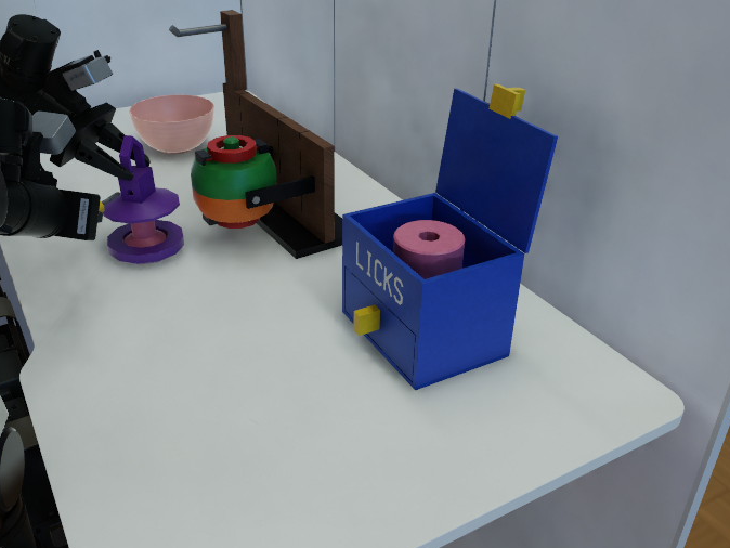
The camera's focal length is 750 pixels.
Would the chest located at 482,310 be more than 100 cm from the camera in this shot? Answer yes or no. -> No.
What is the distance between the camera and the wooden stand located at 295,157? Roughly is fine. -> Approximately 102 cm.
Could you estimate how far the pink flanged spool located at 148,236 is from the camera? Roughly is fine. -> Approximately 100 cm.
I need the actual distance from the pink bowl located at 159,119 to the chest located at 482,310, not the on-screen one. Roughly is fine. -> Approximately 83 cm.
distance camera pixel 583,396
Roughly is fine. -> Approximately 78 cm.
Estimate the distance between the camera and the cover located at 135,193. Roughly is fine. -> Approximately 96 cm.
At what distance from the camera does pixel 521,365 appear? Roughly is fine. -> Approximately 82 cm.
